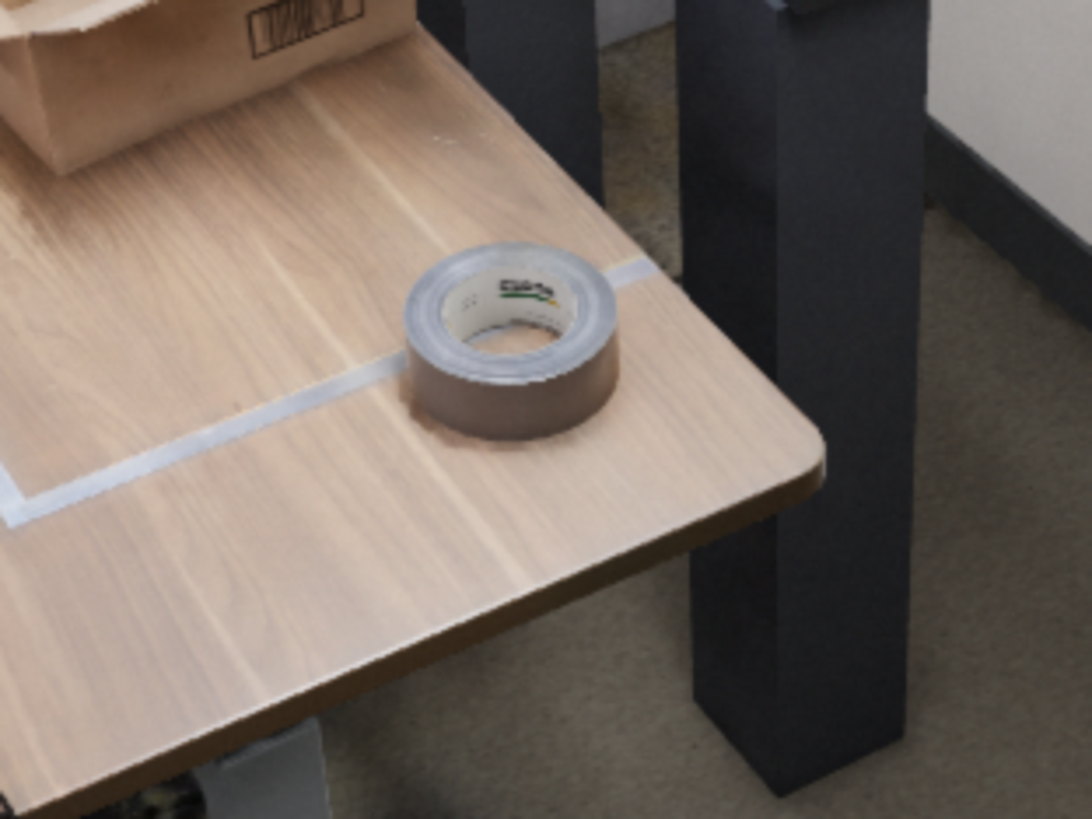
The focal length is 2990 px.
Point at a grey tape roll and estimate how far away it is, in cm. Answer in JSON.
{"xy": [470, 274], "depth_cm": 193.4}
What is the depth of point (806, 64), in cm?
226.2
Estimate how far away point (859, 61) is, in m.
2.286
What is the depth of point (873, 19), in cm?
226.9
